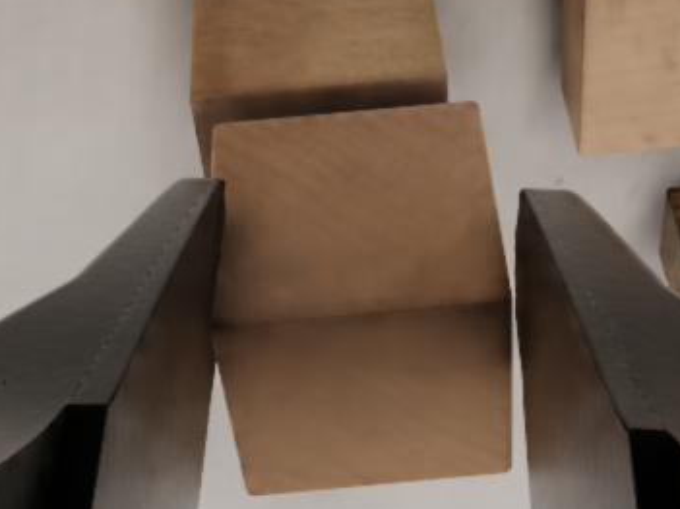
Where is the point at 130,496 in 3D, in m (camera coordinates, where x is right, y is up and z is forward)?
(-0.014, -0.016, 0.100)

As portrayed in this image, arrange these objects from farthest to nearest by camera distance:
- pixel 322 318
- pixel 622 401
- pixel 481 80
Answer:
pixel 481 80 → pixel 322 318 → pixel 622 401

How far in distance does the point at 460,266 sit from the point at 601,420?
0.05 metres

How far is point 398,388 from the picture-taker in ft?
0.50

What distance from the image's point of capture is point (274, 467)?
16.2 cm

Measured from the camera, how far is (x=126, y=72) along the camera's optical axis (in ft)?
0.68

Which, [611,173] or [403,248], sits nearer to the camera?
[403,248]

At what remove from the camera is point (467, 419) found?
0.515ft

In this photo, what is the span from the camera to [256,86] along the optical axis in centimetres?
17.2

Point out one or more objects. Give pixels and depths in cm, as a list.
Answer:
- wood cube (330, 391): 15.3 cm

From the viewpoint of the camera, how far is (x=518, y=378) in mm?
260

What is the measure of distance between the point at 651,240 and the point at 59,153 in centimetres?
9.4

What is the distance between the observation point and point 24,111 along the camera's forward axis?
0.692 feet

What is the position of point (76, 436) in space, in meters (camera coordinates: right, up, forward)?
(-0.015, -0.011, 0.088)

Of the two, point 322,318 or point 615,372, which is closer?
point 615,372

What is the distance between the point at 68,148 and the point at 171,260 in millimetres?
103

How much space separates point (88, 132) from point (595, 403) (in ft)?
0.43

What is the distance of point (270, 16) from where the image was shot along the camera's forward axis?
181 mm
